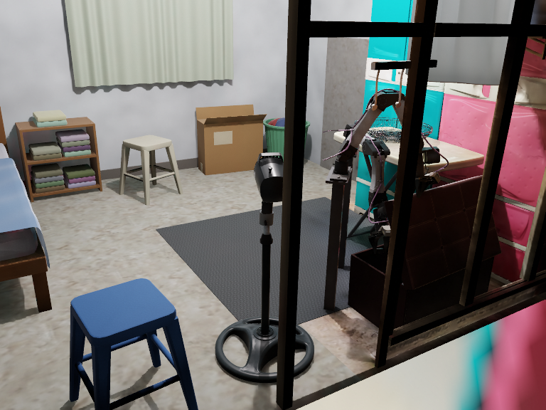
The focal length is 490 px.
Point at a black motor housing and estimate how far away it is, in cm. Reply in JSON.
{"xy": [271, 175], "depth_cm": 178.0}
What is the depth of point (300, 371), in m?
2.02
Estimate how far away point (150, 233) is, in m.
3.28
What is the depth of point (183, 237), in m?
3.24
